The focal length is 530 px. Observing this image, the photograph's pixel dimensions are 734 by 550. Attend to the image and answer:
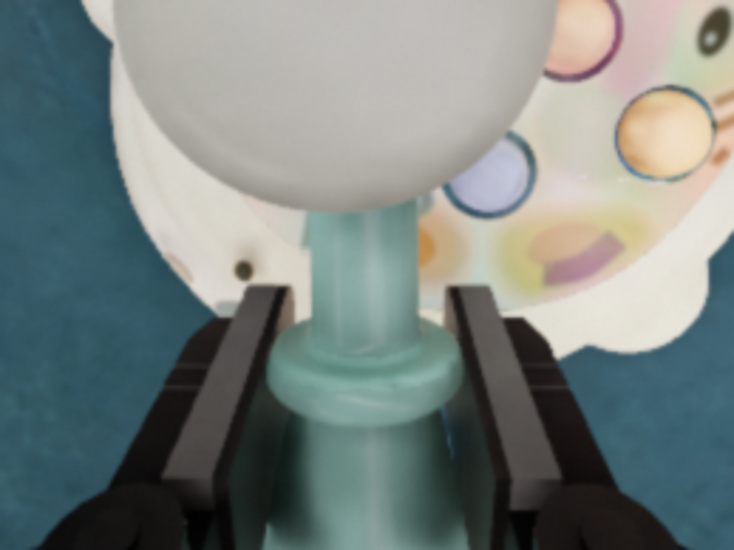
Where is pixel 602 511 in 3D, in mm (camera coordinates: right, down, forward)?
(21, 18, 53)

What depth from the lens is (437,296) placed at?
151mm

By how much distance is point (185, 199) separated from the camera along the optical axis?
5.76 inches

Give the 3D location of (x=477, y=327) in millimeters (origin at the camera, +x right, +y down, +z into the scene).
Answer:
(16, 5, 79)

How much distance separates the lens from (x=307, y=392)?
0.07 m

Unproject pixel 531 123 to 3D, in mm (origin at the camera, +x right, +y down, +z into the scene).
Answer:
(42, -41, 127)

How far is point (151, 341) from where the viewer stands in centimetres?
22.3

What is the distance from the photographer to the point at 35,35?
0.17 m

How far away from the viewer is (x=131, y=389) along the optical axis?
23.4cm

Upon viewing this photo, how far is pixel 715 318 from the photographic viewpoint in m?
0.20

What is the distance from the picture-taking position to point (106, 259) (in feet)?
0.69

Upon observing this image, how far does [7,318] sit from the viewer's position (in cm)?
22.3
